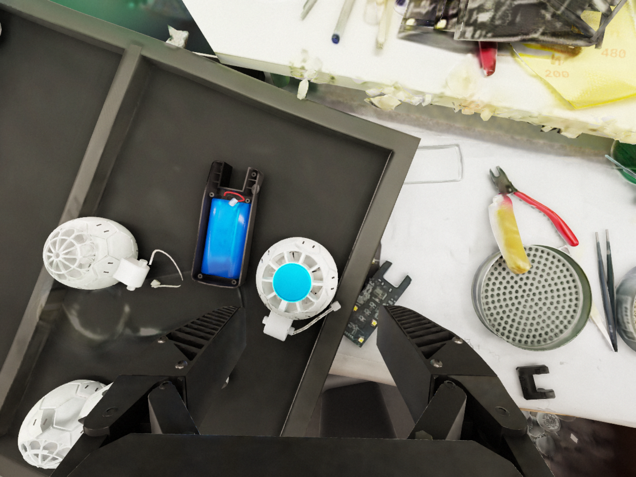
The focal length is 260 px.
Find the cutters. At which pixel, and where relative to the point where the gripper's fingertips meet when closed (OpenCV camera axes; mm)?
(515, 261), offset (204, -23, 104)

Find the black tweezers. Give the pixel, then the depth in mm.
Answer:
[610,323], 292 mm

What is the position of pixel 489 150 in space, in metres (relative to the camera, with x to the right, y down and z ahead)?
(0.205, -0.105, 0.310)

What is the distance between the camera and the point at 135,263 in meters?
0.22

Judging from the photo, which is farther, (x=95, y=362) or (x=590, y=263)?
(x=590, y=263)

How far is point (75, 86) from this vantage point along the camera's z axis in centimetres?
26.3

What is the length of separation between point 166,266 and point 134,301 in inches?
1.85

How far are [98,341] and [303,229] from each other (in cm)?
23.0

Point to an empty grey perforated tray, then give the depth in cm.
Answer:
[560, 281], 29.0 cm

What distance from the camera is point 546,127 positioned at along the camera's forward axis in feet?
0.78

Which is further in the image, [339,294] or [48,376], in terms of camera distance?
[48,376]

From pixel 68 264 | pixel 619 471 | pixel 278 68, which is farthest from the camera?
pixel 619 471

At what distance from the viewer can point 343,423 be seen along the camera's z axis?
0.61 metres

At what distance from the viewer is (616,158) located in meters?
0.30

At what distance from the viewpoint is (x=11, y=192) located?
0.871 ft

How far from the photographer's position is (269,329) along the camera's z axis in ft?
0.68

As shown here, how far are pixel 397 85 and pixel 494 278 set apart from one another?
0.23 m

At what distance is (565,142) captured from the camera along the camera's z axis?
30.6 centimetres

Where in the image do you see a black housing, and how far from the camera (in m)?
(222, 268), 0.230 m

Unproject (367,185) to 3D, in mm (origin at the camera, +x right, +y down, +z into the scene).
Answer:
(47, -51, 246)

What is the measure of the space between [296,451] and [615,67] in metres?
0.35
